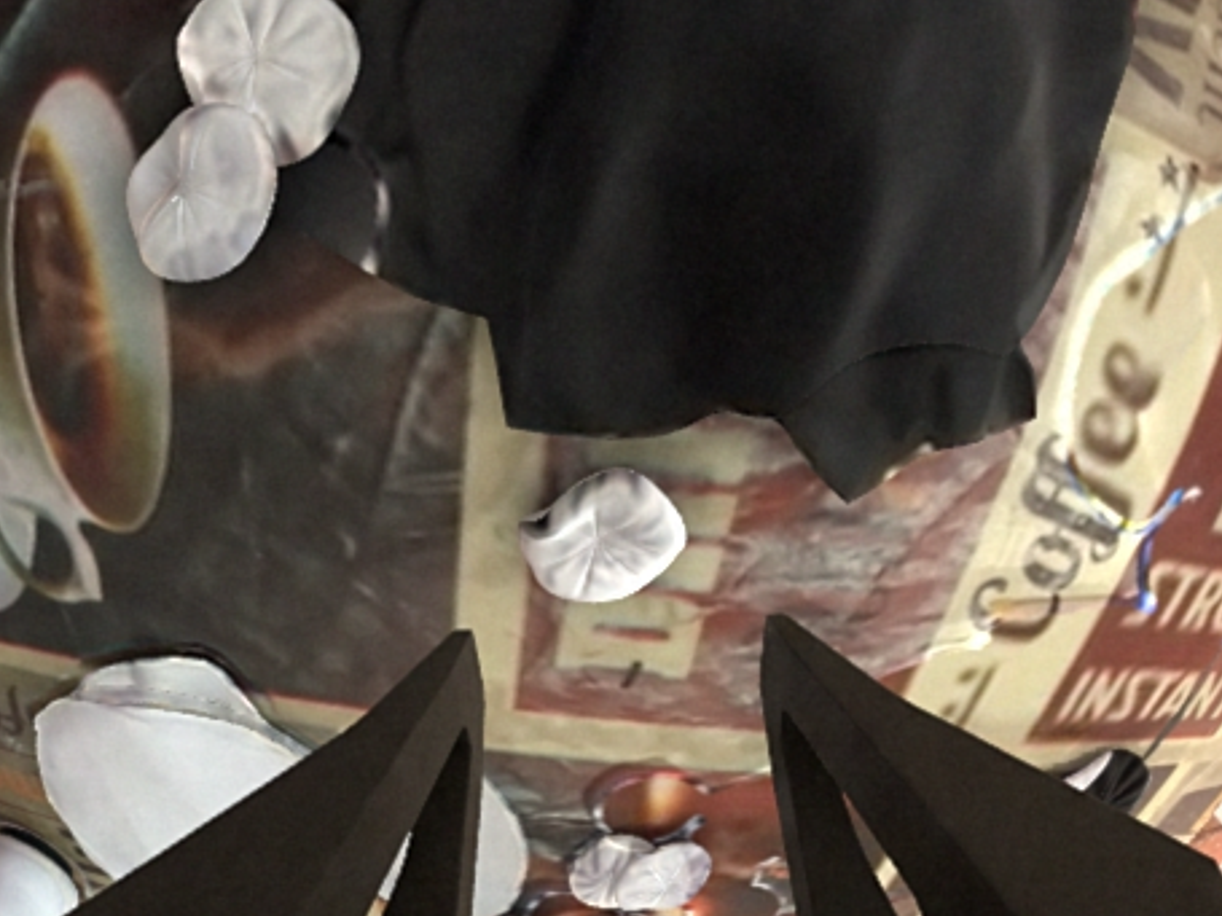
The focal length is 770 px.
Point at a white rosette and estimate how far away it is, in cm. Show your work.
Pixel: (635, 522)
Edges: (537, 581), (665, 499)
Span in pixels = √((665 − 537)² + (581 − 499)²) = 152 px
Real span ≈ 2.9 cm
Distance from the camera = focal length × real span / span in pixels = 770 × 2.9 / 152 = 14.7 cm
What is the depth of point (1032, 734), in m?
0.184
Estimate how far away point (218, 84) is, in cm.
9.6
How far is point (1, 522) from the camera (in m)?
0.145
